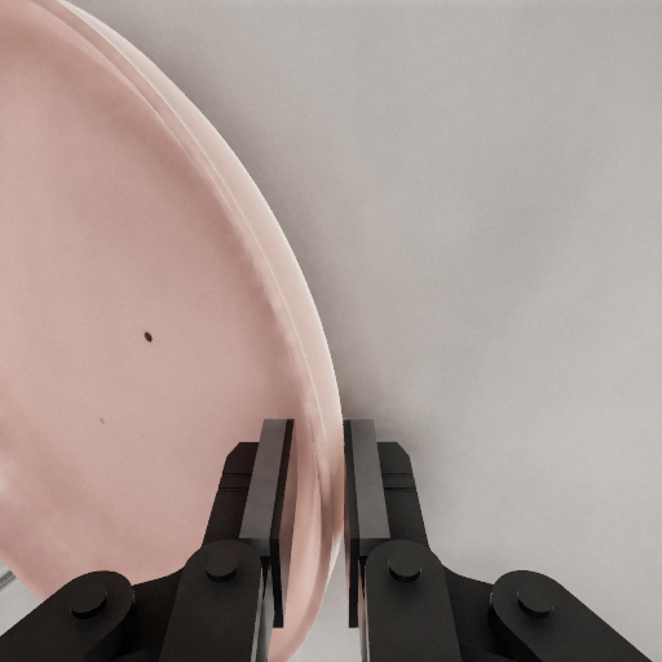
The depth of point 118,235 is 154 millimeters.
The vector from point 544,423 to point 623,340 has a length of 24 millimeters.
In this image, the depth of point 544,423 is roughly 120 millimeters.
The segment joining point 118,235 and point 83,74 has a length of 40 millimeters.
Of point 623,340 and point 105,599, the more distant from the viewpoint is point 623,340.
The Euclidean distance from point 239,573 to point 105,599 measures 19 millimeters.
